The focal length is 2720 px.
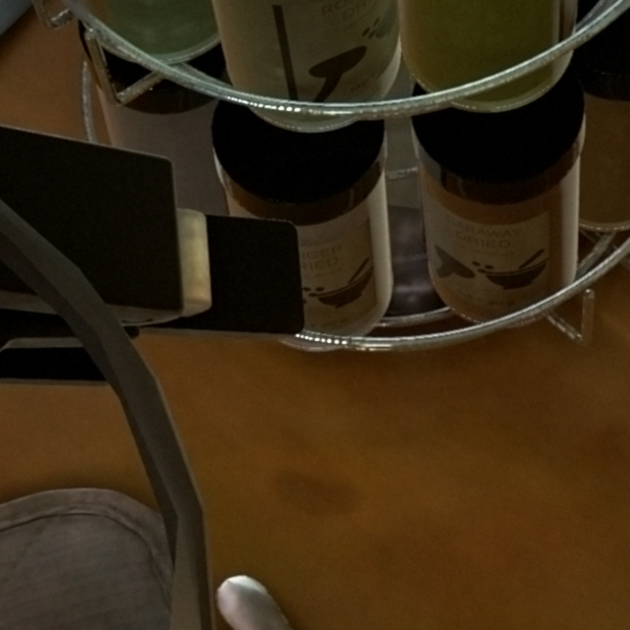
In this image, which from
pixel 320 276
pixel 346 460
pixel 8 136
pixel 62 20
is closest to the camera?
pixel 8 136

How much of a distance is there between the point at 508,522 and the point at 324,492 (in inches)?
2.06

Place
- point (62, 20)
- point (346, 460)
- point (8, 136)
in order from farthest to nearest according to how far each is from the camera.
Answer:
point (346, 460)
point (62, 20)
point (8, 136)

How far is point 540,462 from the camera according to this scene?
0.764 m

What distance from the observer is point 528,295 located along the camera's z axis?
74.5 cm

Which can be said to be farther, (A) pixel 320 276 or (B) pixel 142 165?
(A) pixel 320 276

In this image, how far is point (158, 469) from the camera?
1.075 ft

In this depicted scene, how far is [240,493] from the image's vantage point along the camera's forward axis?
0.765 m

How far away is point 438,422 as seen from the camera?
2.533ft

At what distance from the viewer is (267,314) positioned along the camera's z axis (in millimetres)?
498

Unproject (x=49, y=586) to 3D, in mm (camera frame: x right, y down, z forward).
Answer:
(-72, 74, 739)

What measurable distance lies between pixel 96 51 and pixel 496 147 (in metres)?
0.111

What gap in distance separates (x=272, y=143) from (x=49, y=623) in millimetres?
148

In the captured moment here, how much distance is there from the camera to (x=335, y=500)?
762 mm

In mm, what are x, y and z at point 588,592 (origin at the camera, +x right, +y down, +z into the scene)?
(75, 76, 745)

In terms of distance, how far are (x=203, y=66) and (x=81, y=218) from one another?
10.57 inches

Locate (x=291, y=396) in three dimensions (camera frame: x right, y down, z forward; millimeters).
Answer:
(-7, 23, 779)

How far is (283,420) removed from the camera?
0.775 m

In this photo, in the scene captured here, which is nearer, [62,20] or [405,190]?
[62,20]

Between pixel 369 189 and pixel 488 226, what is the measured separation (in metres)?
0.035

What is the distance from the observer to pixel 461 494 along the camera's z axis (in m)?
0.761

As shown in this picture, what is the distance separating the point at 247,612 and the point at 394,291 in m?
0.106

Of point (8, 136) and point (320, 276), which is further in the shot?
point (320, 276)
